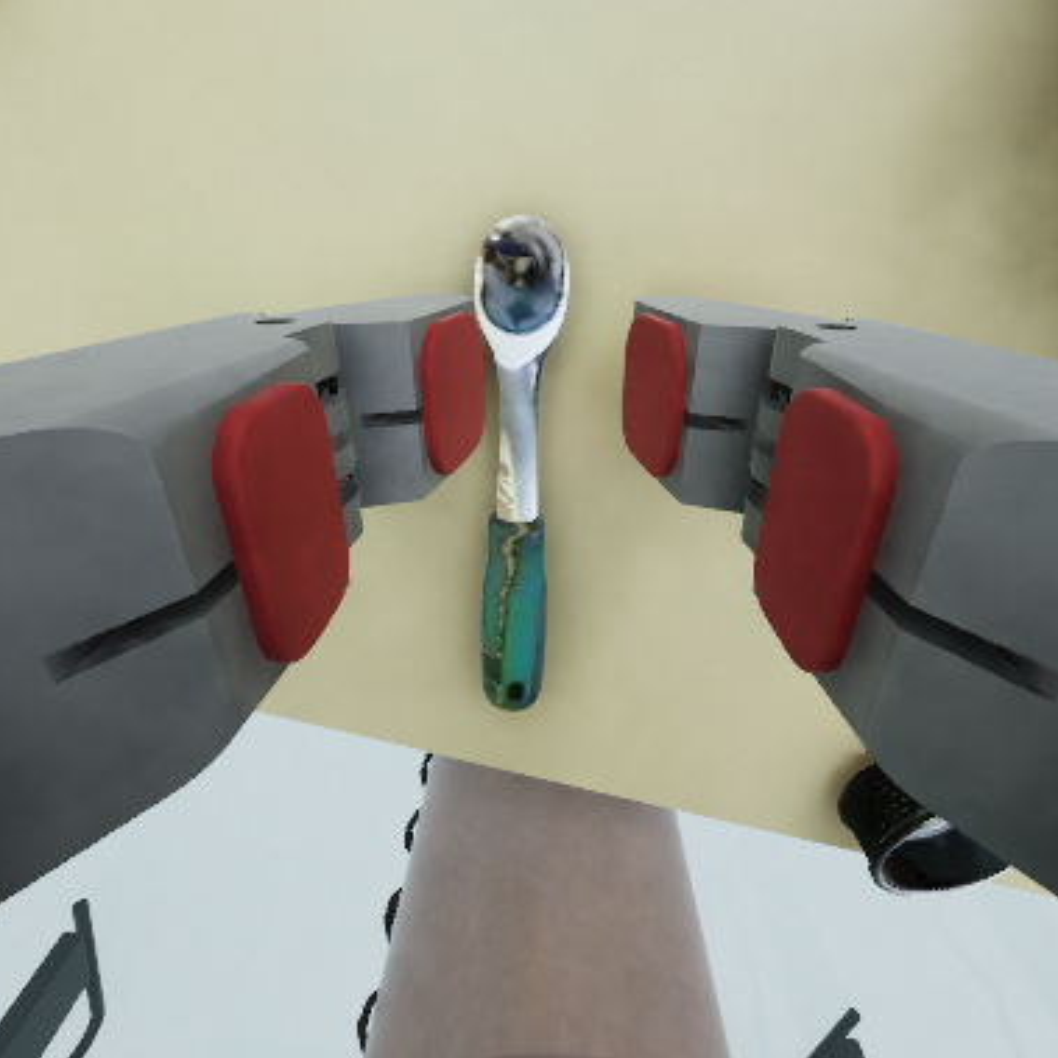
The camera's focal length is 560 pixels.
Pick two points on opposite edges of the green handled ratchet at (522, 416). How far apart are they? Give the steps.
Real size: about 14.9 cm
Edge pixels: (522, 215), (522, 711)
Size in pixels = 711 - 215 = 496 px
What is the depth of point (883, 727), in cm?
5.5
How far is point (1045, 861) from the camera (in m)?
0.05
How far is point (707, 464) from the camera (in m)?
0.10
